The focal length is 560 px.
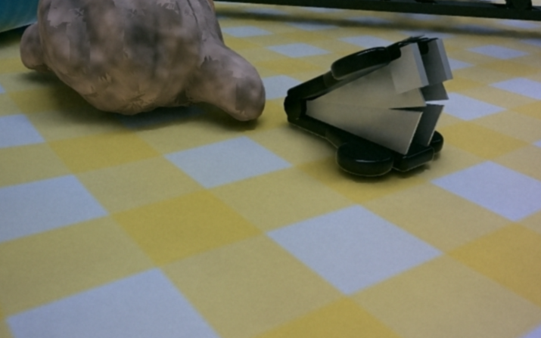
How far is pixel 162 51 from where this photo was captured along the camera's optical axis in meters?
0.18

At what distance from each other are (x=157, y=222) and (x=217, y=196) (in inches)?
0.78

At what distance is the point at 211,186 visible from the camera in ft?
0.50

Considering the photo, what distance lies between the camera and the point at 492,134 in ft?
0.66

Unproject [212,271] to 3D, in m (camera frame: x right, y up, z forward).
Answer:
(-0.012, -0.021, 0.115)

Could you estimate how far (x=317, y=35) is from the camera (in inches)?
13.73

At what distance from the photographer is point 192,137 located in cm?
18.5

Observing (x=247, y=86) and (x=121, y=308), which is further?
(x=247, y=86)

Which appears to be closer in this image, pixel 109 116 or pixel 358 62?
pixel 358 62

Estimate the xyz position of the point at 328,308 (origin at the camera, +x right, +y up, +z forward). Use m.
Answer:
(0.011, -0.027, 0.107)

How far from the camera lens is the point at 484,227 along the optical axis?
13.9cm

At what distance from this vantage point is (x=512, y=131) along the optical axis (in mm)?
204

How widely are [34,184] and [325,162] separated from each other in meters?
0.08

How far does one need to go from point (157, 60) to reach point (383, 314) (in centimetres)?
11.6

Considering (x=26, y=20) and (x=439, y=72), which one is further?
(x=26, y=20)

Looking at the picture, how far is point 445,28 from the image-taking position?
1.308 feet
